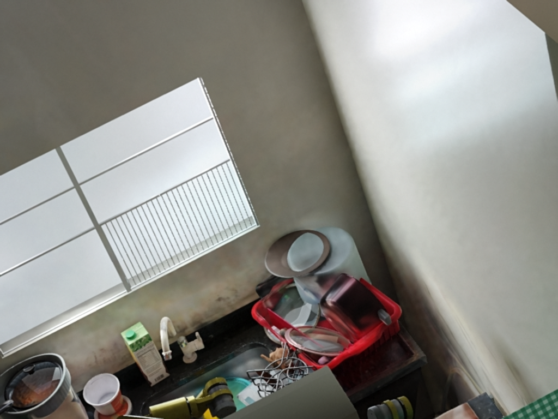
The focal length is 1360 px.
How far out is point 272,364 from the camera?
14.214 ft

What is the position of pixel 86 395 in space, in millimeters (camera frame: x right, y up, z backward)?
(-623, -602, -4396)

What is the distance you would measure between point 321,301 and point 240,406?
46.1 cm

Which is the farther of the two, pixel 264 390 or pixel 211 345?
pixel 211 345

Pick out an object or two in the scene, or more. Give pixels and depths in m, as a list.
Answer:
- juice carton [143,346]: 4.359 m
- maroon pot [358,318]: 4.168 m
- plastic container [101,396]: 4.466 m
- plate [274,261]: 4.402 m
- metal wire rack [313,366]: 4.081 m

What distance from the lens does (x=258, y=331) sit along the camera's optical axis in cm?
450.6

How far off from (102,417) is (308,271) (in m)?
0.83

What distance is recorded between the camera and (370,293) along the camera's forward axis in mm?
4180

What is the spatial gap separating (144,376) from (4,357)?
1.514 feet

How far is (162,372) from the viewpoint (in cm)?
445.1

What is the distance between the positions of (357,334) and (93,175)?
0.94m

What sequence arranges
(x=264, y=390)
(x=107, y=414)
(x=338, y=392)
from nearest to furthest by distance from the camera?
1. (x=338, y=392)
2. (x=264, y=390)
3. (x=107, y=414)

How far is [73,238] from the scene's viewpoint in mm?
4170

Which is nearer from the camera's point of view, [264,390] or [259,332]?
[264,390]

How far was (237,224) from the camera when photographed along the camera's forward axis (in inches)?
175.35

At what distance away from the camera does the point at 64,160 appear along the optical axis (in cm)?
400.4

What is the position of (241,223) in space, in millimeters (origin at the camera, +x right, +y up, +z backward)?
(-122, -47, -4450)

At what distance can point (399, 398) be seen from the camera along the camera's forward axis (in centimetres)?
352.1
